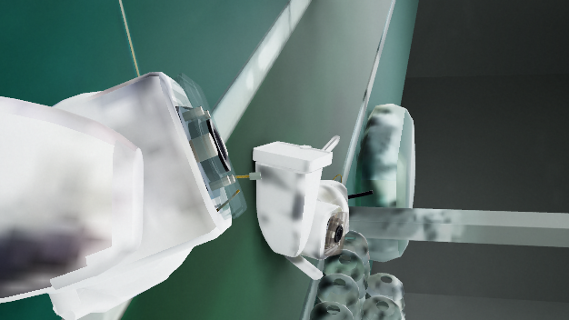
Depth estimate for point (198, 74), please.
Estimated at 60.2 cm.
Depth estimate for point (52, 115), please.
Estimated at 19.2 cm.
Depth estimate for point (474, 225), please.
Estimated at 117.4 cm.
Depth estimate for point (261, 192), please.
Estimated at 76.8 cm.
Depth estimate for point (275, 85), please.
Estimated at 86.2 cm.
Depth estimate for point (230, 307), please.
Estimated at 69.5 cm.
